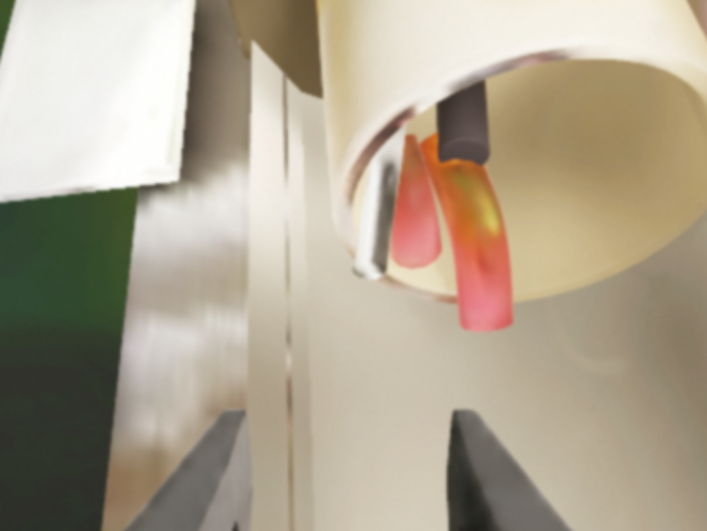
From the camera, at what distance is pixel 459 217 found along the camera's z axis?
207mm

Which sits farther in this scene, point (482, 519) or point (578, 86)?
point (578, 86)

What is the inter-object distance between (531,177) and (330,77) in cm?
7.0

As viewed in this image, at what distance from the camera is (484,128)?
20.4 cm

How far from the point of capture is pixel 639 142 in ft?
0.73

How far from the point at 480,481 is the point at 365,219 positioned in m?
0.09

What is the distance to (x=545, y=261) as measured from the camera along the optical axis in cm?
22.7

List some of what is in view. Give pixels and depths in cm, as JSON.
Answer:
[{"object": "silver pen", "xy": [370, 264], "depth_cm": 17.0}]

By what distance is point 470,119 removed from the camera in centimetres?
20.3

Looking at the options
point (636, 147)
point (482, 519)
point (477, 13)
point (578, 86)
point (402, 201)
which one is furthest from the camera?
point (578, 86)

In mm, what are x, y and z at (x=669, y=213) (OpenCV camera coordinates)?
(74, -12, 207)

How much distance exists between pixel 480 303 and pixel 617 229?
41 millimetres

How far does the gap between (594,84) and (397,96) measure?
0.10 metres

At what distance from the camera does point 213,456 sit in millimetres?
100

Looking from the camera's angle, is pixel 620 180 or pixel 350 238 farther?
pixel 620 180

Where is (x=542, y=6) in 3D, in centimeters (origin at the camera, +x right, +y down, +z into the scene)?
(3.5, -4.7, 16.7)

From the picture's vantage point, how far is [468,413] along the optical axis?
113 millimetres

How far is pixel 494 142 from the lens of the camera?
25.8 cm
